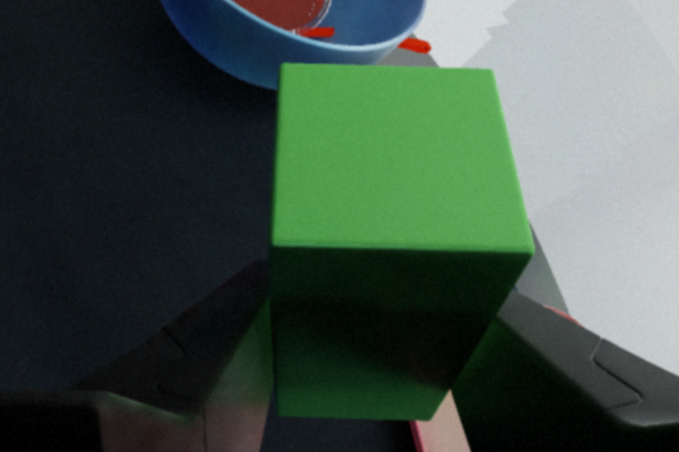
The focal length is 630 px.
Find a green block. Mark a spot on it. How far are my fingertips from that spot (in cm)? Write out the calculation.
Where the fingertips would meet: pixel (346, 289), depth: about 11.3 cm
Green block: pixel (415, 287), depth: about 7.2 cm
Ahead = object depth - fingertip depth = 7.2 - 11.3 = -4.1 cm
Right of the fingertips: about 0.5 cm
Down from the fingertips: about -0.6 cm
Straight-line distance = sqrt(ahead^2 + right^2 + down^2) = sqrt((-4.1)^2 + 0.5^2 + (-0.6)^2) = 4.2 cm
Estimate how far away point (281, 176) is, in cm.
7.1
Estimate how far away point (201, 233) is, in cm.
29.0
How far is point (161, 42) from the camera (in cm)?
33.8
